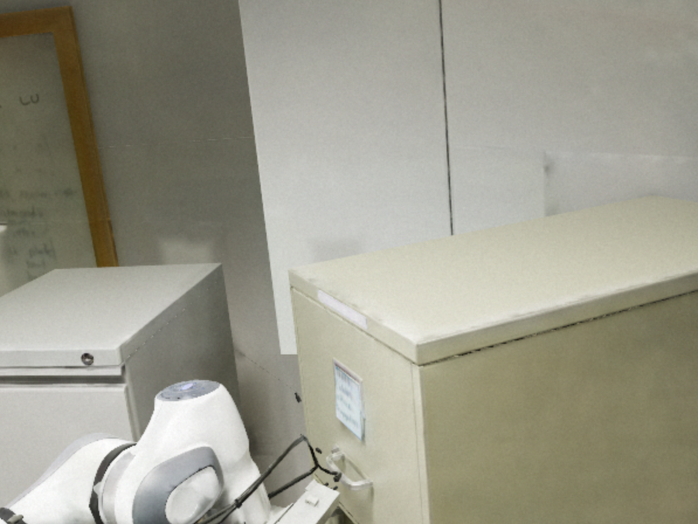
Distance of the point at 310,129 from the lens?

About 1.52 metres.

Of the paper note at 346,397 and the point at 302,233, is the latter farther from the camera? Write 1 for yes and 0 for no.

1

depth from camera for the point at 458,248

Looks like 1.17 metres.

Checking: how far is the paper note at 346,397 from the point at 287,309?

Roughly 0.65 metres in a straight line.

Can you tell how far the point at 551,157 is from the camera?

It's roughly 1.45 metres from the lens.

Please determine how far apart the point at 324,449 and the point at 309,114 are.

Around 0.68 metres, point to point.

